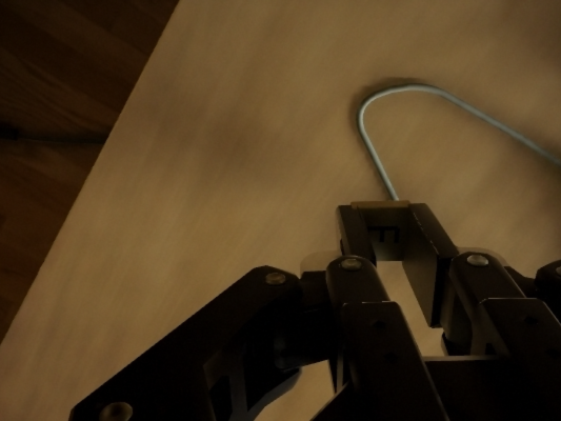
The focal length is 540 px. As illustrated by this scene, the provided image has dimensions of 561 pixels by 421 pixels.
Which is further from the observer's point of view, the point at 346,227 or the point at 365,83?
the point at 365,83

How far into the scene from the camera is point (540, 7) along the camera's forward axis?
17.0 cm

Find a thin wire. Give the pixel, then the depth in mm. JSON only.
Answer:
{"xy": [459, 102], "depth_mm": 179}

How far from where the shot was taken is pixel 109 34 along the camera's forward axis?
0.878 m

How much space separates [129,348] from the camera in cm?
22.1

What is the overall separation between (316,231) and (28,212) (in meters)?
0.937

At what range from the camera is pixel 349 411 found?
0.088m

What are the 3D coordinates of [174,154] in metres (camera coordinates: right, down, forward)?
(-0.037, -0.020, 0.188)

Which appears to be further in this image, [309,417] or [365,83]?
[309,417]

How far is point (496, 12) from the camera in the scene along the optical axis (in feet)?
0.558

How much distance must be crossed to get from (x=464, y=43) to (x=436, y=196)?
0.175 feet

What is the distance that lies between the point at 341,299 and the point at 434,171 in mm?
95

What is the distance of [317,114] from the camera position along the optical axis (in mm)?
183

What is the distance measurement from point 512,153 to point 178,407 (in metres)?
0.151

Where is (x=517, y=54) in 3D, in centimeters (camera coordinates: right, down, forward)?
(7.7, -5.1, 17.5)

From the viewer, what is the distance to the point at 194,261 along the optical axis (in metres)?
0.205

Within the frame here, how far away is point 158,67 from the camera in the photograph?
176 mm

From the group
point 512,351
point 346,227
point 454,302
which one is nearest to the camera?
point 512,351
